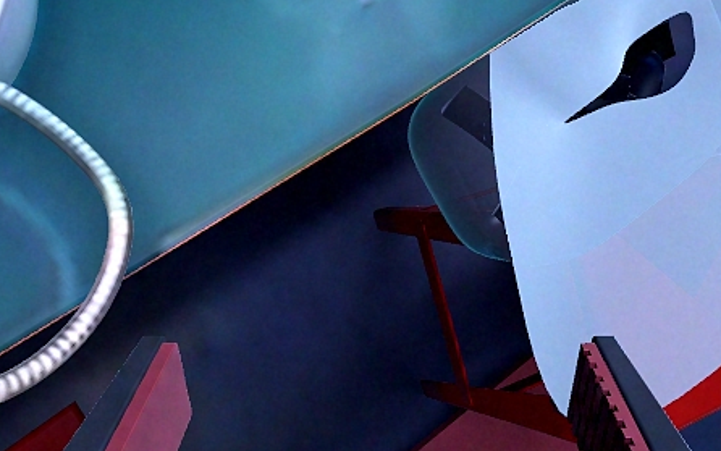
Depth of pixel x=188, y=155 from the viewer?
About 19.9 centimeters.
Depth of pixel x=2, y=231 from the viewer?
About 18.2 centimeters.
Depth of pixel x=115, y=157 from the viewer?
About 19.2 centimeters.
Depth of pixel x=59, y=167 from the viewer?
About 18.8 centimeters.
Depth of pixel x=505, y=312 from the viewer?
About 106.6 centimeters.
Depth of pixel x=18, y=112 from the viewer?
About 15.4 centimeters.
